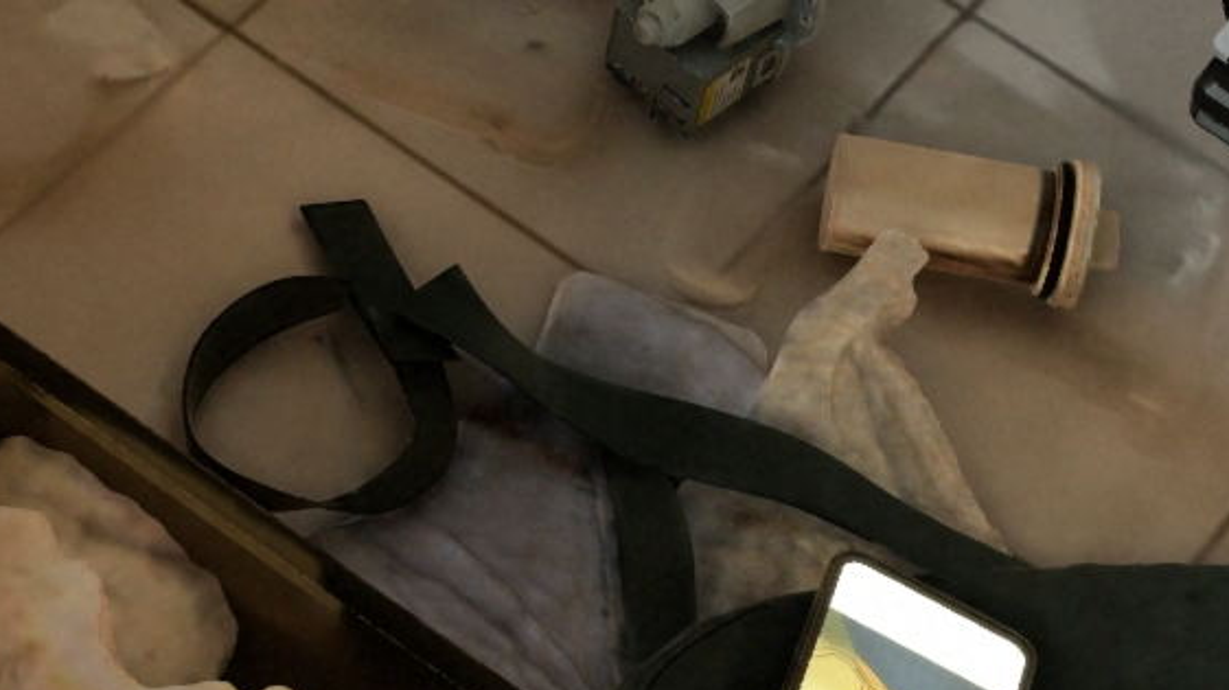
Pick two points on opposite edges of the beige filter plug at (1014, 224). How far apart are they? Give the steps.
Real size: about 11.2 cm
Edges: (823, 192), (1119, 242)
Apparent size = sqrt((1119 - 823)^2 + (242 - 192)^2) = 300 px
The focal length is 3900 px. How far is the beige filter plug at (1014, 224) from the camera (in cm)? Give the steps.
Depth = focal length * real size / apparent size = 3900 * 11.2 / 300 = 145.6 cm
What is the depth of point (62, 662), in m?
0.98
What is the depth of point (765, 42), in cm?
143.6
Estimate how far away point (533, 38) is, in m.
1.47
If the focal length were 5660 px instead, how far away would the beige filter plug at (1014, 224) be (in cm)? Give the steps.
Depth = focal length * real size / apparent size = 5660 * 11.2 / 300 = 211.3 cm
